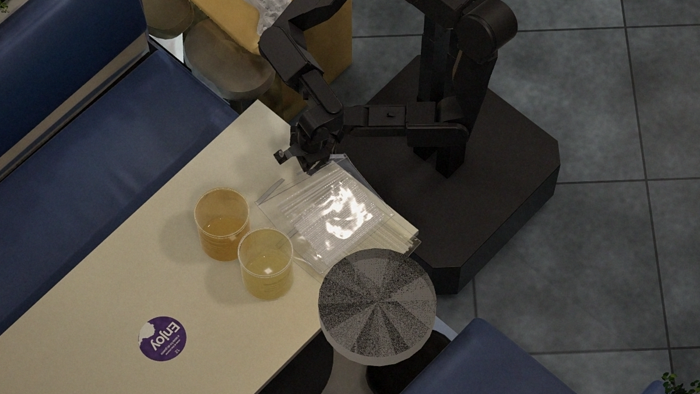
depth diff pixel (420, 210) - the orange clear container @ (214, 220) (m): 0.72
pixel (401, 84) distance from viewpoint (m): 5.42
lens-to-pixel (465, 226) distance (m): 5.19
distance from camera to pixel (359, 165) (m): 5.29
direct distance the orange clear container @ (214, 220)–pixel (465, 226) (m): 1.01
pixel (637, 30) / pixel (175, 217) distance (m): 2.07
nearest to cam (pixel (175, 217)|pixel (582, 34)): pixel (175, 217)
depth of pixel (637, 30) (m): 5.81
